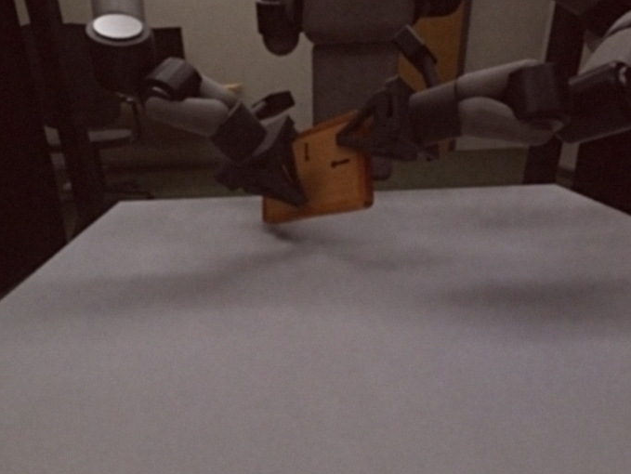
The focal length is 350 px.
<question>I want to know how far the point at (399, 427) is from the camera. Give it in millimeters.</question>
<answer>251</answer>
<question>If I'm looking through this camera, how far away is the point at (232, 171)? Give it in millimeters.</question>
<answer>384</answer>
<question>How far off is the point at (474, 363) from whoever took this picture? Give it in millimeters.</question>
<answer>301</answer>
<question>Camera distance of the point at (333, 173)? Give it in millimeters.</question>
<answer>436</answer>
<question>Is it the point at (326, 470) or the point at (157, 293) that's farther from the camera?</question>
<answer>point at (157, 293)</answer>
